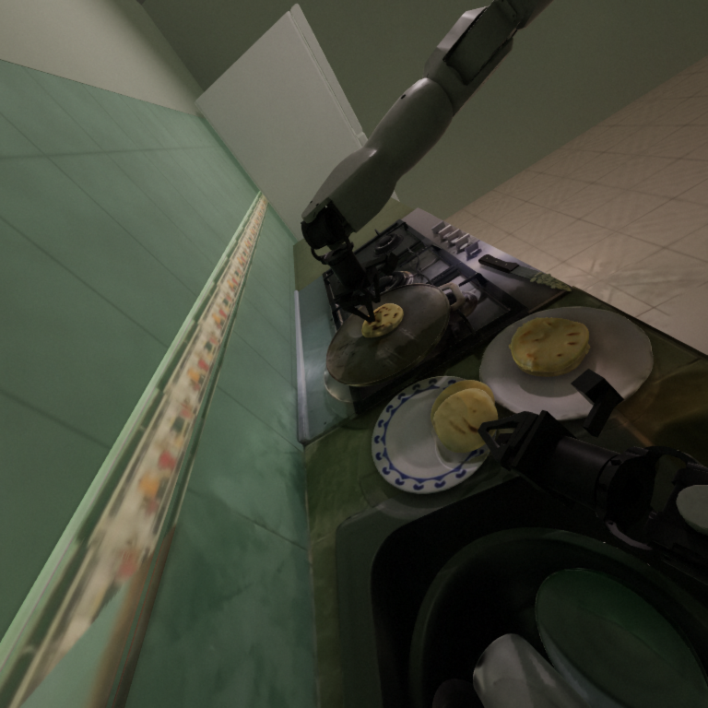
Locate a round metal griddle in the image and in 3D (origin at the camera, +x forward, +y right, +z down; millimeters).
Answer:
(426, 322), at (683, 152, -67)

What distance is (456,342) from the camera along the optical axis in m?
0.660

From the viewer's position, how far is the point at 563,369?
47.6 cm

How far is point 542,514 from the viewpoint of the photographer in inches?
18.76

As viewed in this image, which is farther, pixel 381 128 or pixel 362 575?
pixel 381 128

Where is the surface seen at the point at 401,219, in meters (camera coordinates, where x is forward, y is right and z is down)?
(1.292, 0.189, -0.533)

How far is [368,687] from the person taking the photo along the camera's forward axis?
365 millimetres

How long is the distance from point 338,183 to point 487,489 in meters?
0.553

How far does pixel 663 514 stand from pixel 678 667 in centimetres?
24.5

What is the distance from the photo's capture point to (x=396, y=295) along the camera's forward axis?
82.6cm

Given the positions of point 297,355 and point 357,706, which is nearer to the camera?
point 357,706

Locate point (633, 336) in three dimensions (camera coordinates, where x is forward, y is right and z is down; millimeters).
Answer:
(450, 388, -25)

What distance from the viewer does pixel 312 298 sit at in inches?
49.09

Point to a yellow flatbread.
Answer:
(550, 352)

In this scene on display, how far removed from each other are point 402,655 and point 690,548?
1.188ft

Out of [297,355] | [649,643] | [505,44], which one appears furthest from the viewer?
[297,355]

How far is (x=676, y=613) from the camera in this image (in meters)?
0.328

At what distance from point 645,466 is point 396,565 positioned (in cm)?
35.5

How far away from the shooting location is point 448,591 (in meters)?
0.438

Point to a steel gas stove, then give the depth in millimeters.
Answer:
[316, 328], 1049 millimeters
